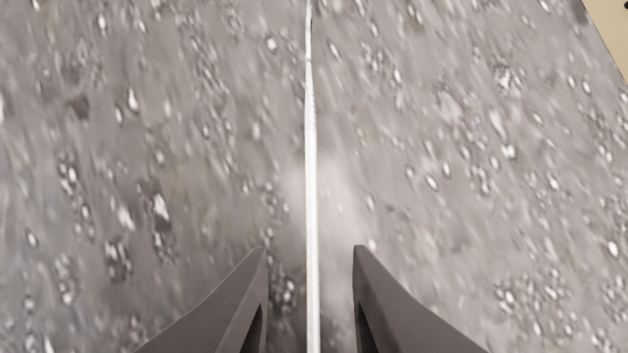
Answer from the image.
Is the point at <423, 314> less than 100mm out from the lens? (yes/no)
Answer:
yes
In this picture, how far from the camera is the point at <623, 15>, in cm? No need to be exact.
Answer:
about 112cm
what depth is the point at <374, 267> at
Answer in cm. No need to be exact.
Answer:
about 9cm
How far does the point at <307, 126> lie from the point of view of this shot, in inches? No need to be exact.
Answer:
about 6in
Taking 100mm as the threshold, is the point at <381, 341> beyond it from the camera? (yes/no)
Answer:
no
